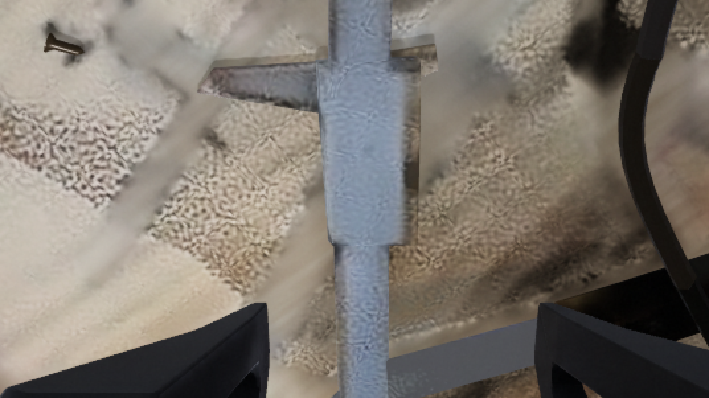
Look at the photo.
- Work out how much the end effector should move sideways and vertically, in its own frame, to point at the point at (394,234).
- Right 2 mm / down 20 mm
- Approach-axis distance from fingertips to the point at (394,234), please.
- 92 mm
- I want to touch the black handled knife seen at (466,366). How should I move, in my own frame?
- Right 27 mm / down 70 mm / forward 91 mm
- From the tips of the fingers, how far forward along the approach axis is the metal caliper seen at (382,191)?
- 92 mm
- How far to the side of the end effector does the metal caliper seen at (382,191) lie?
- Left 2 mm
